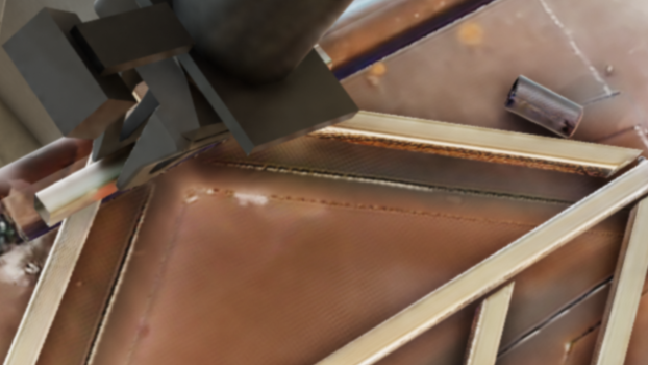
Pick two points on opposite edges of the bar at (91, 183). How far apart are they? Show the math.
Real span: about 1.5 cm
Endpoints: (83, 168), (99, 199)
Apparent span = sqrt((99 - 83)^2 + (199 - 168)^2) = 35 px
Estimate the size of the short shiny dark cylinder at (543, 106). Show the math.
Real span: about 3.8 cm
Endpoints: (510, 90), (578, 124)
Apparent span = sqrt((578 - 510)^2 + (124 - 90)^2) = 76 px
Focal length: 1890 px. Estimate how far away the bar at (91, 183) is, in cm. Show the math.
Depth = focal length * real span / apparent span = 1890 * 1.5 / 35 = 81.0 cm
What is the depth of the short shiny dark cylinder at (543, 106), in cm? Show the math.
Depth = focal length * real span / apparent span = 1890 * 3.8 / 76 = 94.5 cm
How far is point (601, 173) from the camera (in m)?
0.904
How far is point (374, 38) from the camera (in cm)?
91.5
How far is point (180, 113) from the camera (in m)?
0.739
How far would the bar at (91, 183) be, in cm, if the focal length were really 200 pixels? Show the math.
Depth = focal length * real span / apparent span = 200 * 1.5 / 35 = 8.6 cm
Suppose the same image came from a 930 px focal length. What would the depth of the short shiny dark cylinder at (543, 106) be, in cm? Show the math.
Depth = focal length * real span / apparent span = 930 * 3.8 / 76 = 46.5 cm
